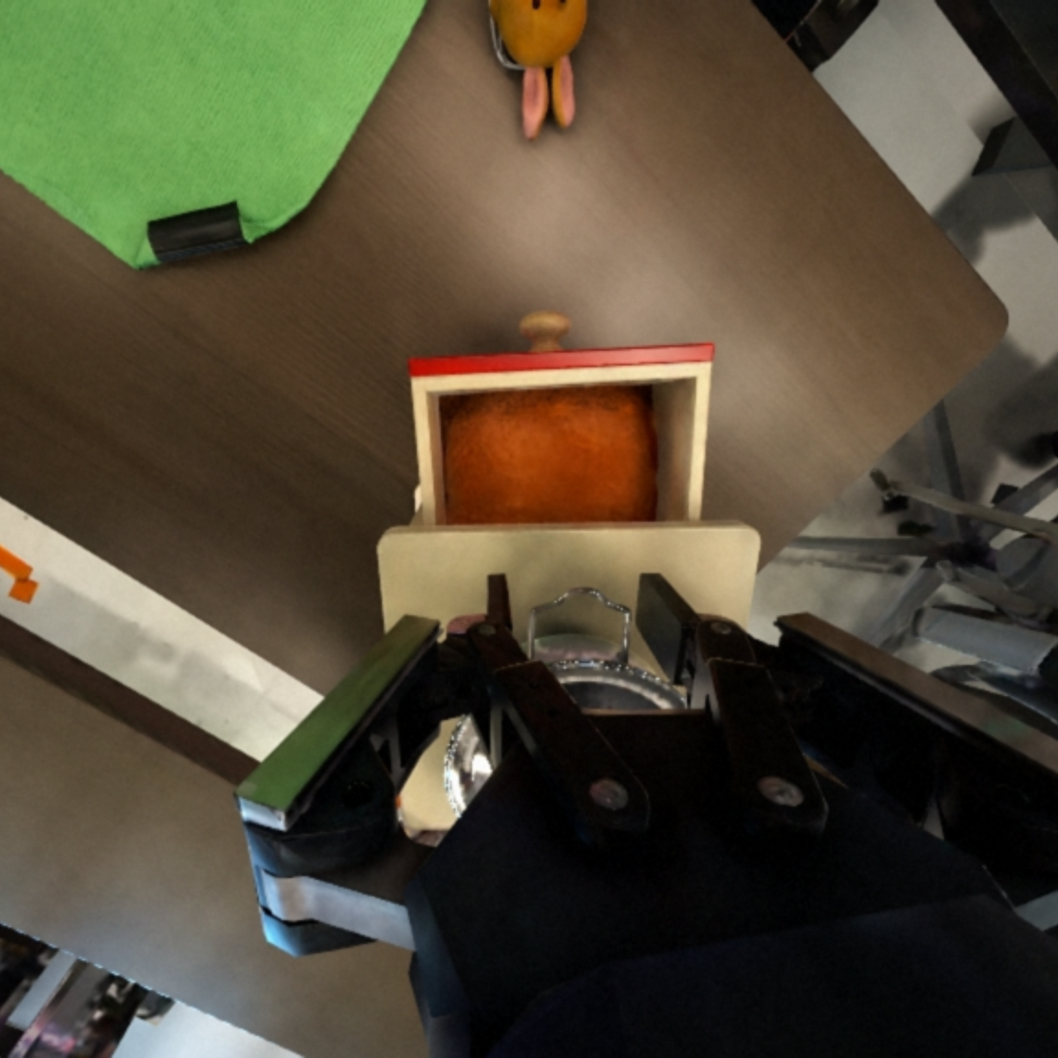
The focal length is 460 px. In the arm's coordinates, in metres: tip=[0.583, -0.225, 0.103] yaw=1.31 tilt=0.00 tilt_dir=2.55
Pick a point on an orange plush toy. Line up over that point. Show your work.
Orange plush toy: pixel (535, 21)
Where the gripper would land: (563, 581)
Gap right in the picture ≈ -0.008 m
Gap up in the picture ≈ 0.223 m
Picture right, in the arm's axes = (cos(yaw), sin(yaw)) = (cos(1.31), sin(1.31)) = (0.258, 0.966)
Picture up, in the arm's axes = (-sin(yaw), cos(yaw)) = (-0.966, 0.258)
Move = gap right × picture right + gap up × picture up = -0.008 × (0.258, 0.966) + 0.223 × (-0.966, 0.258) = (-0.217, 0.050) m
New position = tip + move = (0.583, -0.225) + (-0.217, 0.050) = (0.366, -0.175) m
Distance to move = √((-0.217)² + 0.050²) = 0.223 m
Lined up before moving (within 0.02 m)? 0.223 ≥ 0.02, so no
